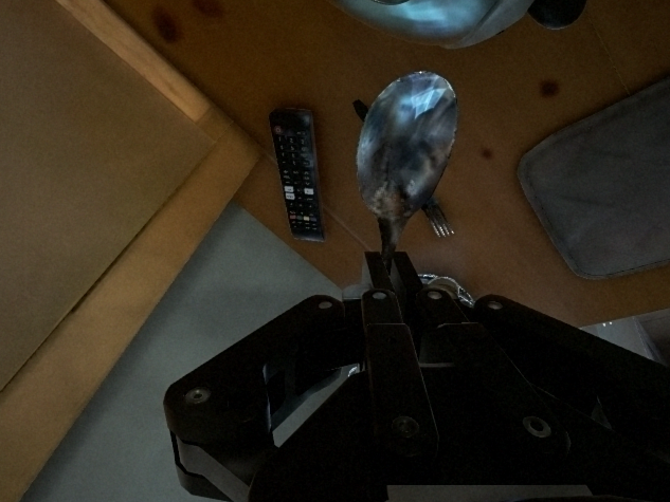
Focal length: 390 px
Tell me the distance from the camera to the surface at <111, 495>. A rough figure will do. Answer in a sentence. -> The camera is 12 inches from the surface at <111, 495>.
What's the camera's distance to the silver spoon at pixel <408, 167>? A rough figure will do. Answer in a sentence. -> It's 6 inches away.
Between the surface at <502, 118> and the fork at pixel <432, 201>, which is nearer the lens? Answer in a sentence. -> The surface at <502, 118> is closest.
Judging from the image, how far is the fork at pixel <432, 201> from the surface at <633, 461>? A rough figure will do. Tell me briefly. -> Roughly 15 inches in a straight line.
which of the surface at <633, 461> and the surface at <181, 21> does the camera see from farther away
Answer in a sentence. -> The farther one is the surface at <181, 21>.
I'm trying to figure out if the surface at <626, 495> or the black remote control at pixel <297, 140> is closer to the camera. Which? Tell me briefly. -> Should be the surface at <626, 495>.
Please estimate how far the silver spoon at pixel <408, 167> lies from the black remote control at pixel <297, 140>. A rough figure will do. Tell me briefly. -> Looks like 11 inches.
